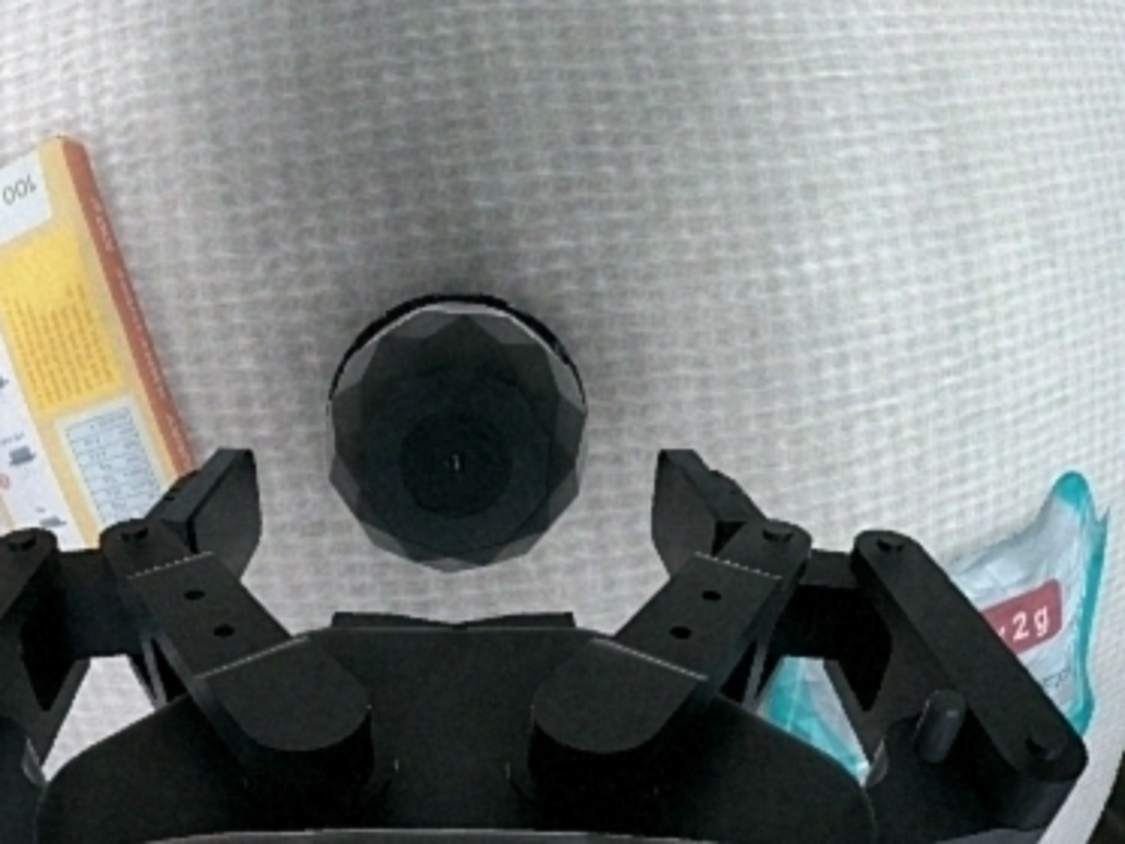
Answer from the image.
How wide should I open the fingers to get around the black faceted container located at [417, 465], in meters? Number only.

0.065

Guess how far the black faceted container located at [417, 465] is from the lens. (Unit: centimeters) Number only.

16.4

